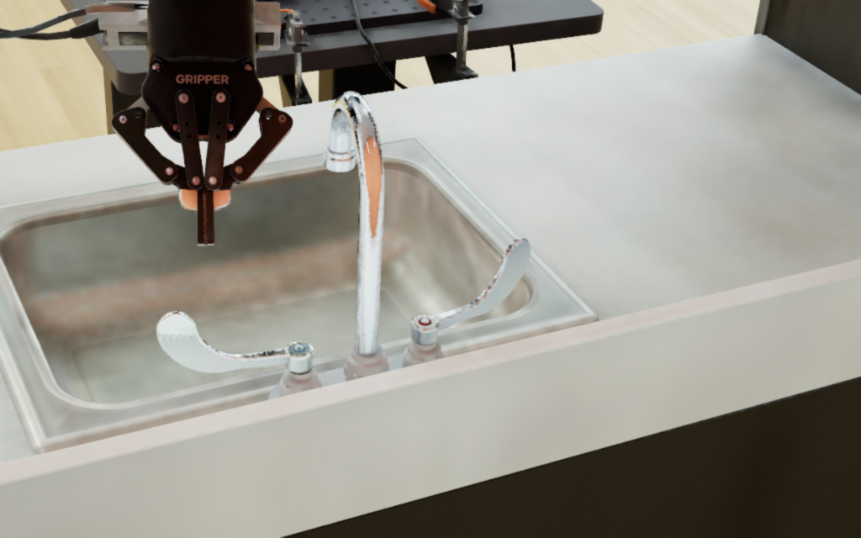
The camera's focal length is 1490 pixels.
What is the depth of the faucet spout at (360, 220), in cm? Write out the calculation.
Actual size ≈ 19.4 cm
Edges: (344, 92), (377, 350)
Size in the image = √((377 − 344)² + (350 − 92)²) = 260 px
Depth = focal length × actual size / size in the image = 1490 × 19.4 / 260 = 111.2 cm
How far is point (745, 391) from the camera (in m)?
1.168
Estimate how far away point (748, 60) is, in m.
1.756
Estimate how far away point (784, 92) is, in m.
1.685
